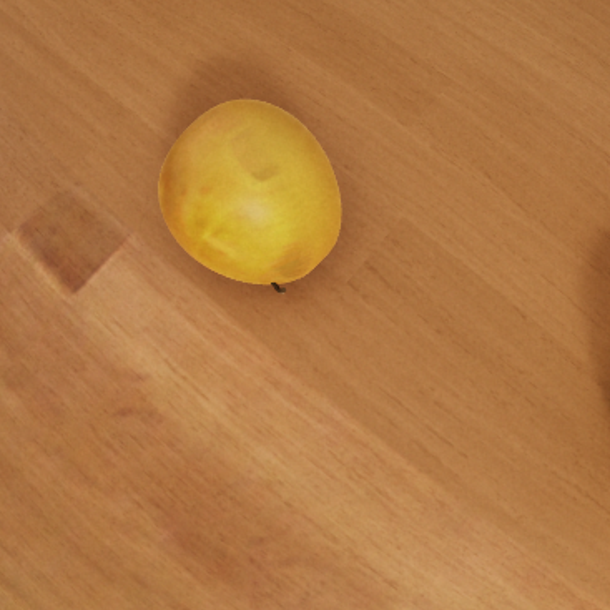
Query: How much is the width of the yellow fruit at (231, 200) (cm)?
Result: 7.6cm
